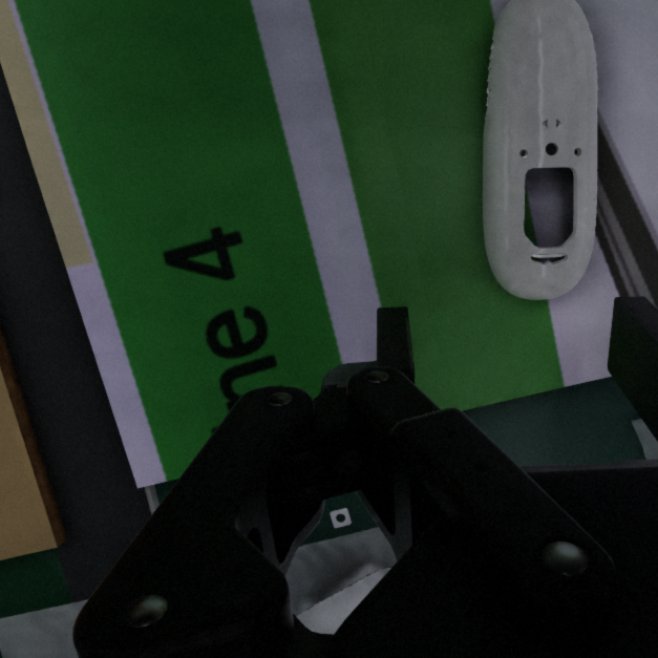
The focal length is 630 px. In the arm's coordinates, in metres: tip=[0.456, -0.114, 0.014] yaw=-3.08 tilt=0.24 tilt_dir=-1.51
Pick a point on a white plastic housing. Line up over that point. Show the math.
White plastic housing: pixel (558, 72)
Going straight down, the gripper lands at: (481, 305)
Gap right in the image ≈ 0.023 m
Gap up in the image ≈ 0.073 m
Image right, in the arm's axes = (cos(yaw), sin(yaw)) = (cos(-3.08), sin(-3.08)) = (-0.998, -0.062)
Image up, in the arm's axes = (-sin(yaw), cos(yaw)) = (0.062, -0.998)
Move = gap right · image right + gap up · image up = 0.023 · (-0.998, -0.062) + 0.073 · (0.062, -0.998) = (-0.018, -0.074) m
Target = tip + move = (0.456, -0.114) + (-0.018, -0.074) = (0.438, -0.188) m
Distance to move = √((-0.018)² + (-0.074)²) = 0.076 m
Lined up already (within 0.02 m)? 0.076 ≥ 0.02, so no
